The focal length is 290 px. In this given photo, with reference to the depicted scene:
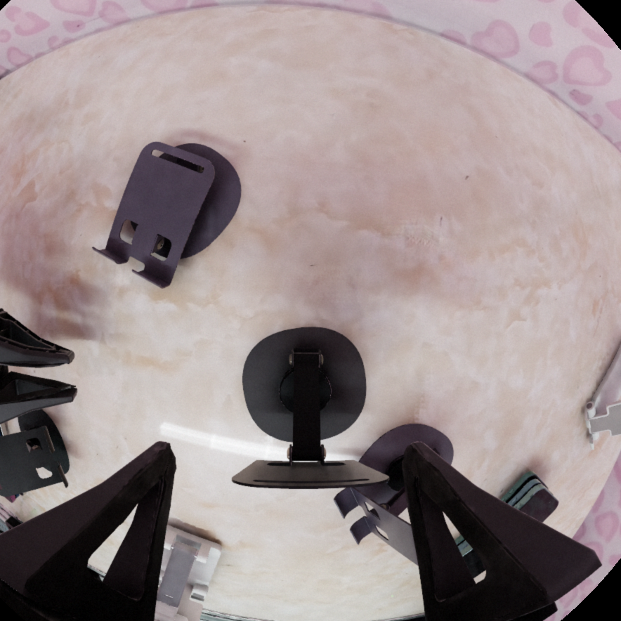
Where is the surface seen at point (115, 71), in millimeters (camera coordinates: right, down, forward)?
(-186, -235, 161)

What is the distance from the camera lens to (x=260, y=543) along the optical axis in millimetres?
200

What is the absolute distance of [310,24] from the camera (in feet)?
0.551

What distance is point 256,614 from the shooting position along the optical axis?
21.2cm

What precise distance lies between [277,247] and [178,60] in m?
0.206

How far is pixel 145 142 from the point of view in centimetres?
17.1

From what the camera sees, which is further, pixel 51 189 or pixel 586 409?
pixel 586 409

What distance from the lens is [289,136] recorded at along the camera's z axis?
0.579 ft

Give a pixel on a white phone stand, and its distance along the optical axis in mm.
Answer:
(596,419), 194 mm

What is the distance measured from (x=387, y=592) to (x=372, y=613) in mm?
65

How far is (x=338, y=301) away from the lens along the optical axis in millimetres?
186

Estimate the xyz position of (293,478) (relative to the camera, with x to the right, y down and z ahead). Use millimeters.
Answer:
(-5, 64, 97)

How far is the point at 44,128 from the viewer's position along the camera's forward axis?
16.0 centimetres

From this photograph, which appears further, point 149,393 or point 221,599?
point 221,599

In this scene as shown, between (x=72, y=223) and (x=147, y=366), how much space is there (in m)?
0.140

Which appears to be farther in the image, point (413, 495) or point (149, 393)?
point (149, 393)

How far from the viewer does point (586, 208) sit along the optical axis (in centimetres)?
19.2

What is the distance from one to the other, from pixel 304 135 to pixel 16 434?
0.346 m
